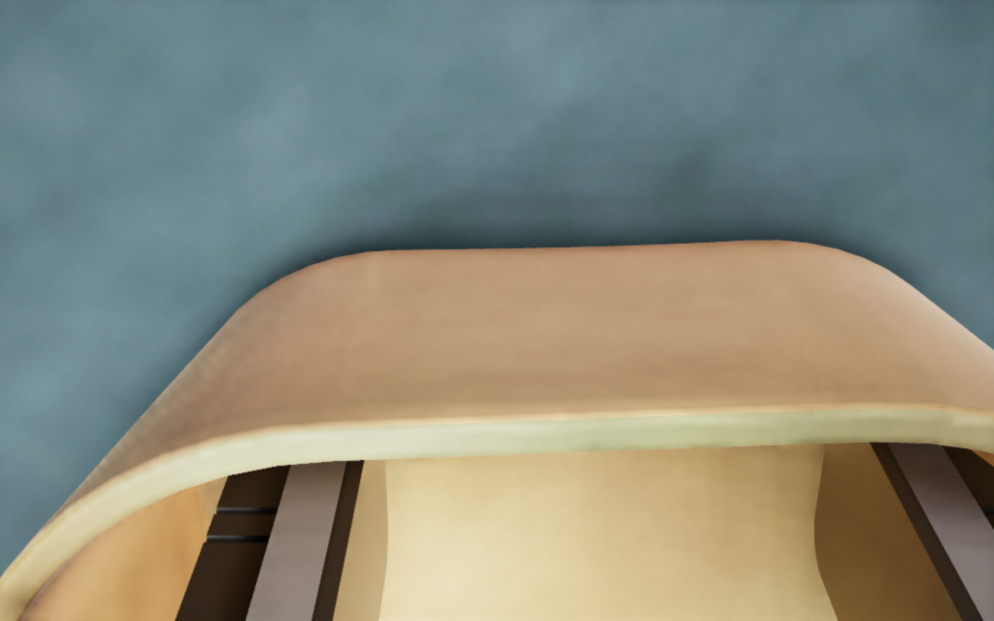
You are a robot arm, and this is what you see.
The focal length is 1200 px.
In which lateral direction, left or right, does the point at (0, 74) sit relative to the gripper?
Left
In which lateral direction, left or right, does the point at (990, 156) sit relative to the gripper?
Right
In which lateral direction, left or right, does the point at (72, 454) sit relative to the gripper?
Left
